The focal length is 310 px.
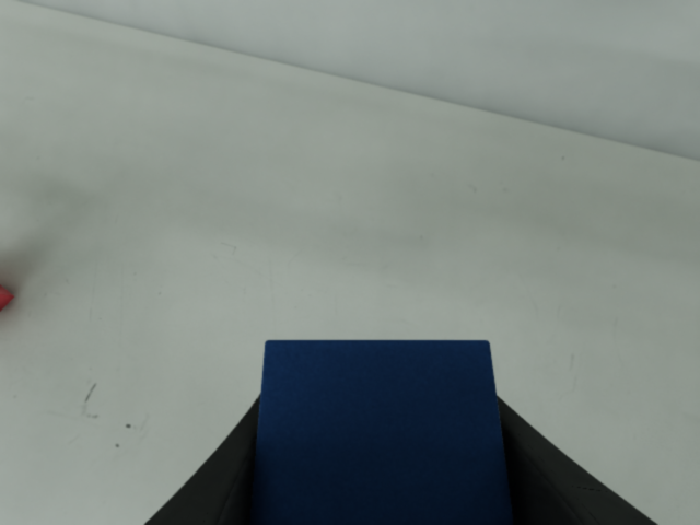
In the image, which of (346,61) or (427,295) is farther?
(346,61)

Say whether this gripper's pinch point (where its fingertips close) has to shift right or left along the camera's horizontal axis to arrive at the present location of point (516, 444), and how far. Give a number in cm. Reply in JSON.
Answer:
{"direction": "right", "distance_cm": 2.8}

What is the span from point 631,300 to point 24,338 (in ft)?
1.690

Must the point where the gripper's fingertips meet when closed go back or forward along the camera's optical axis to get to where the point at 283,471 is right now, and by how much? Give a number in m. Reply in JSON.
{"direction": "back", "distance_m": 0.028}

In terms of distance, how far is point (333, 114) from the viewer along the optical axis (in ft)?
1.026

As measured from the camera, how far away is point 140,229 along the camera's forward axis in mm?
279

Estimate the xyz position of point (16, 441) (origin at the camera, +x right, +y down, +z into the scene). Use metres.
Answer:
(-0.254, 0.137, 0.234)

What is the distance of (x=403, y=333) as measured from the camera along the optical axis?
0.258 metres

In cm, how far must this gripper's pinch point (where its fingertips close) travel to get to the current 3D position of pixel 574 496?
5.0

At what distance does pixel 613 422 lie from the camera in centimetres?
24.2

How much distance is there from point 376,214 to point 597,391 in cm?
23.2

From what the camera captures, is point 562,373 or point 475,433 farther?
point 562,373

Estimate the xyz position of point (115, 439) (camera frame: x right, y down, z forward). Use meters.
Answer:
(-0.180, 0.136, 0.235)

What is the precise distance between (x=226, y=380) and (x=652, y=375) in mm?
347

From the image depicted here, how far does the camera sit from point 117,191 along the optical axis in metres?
0.288

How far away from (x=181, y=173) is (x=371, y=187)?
18.3 cm

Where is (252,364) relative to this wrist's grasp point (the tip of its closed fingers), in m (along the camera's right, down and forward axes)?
(-0.086, 0.038, 0.162)

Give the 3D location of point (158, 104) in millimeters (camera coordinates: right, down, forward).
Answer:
(-196, -162, 314)

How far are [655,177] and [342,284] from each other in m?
0.321

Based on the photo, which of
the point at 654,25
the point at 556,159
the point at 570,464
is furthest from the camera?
the point at 556,159

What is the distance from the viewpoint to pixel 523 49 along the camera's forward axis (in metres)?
0.251

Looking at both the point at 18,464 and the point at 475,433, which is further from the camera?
the point at 18,464

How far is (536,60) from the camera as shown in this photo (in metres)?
0.256

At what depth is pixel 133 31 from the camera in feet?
1.108

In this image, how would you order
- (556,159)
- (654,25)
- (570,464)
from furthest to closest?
(556,159)
(654,25)
(570,464)

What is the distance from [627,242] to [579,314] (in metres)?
0.087

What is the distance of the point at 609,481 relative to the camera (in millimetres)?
231
